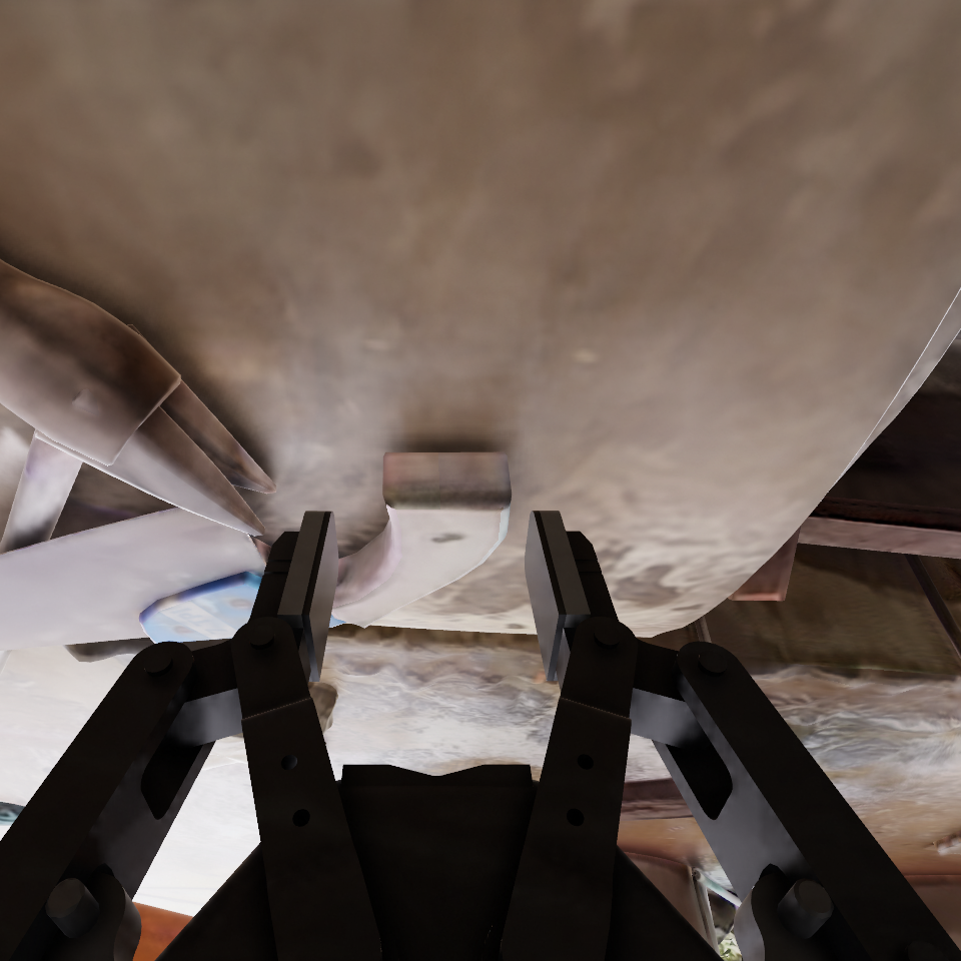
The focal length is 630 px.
Fingertips: closer than 20 cm to point x=314, y=167? (yes/no)
Answer:
yes
Point x=700, y=84 — left of the gripper or not? (yes/no)
Answer:
no
How far would the fingers have to move in a straight line to touch point x=844, y=45 (cm)?
Answer:
13.8 cm
